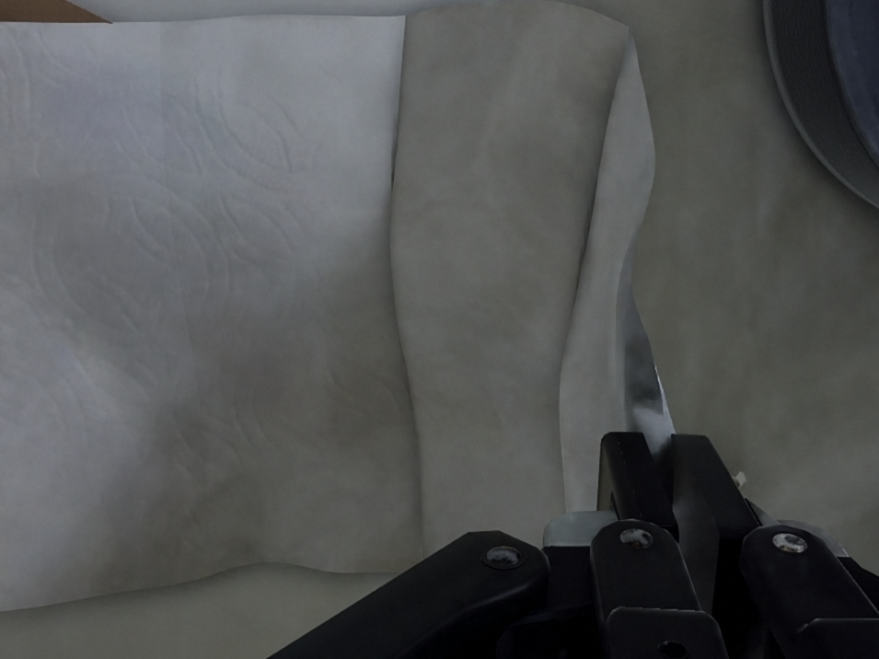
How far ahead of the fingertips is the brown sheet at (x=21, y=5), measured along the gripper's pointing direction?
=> around 113 mm
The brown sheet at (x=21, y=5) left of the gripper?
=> yes
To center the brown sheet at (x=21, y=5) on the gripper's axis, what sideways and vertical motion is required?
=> left: 163 mm; up: 90 mm
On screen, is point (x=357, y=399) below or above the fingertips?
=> above
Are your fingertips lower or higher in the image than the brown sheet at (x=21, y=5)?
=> lower
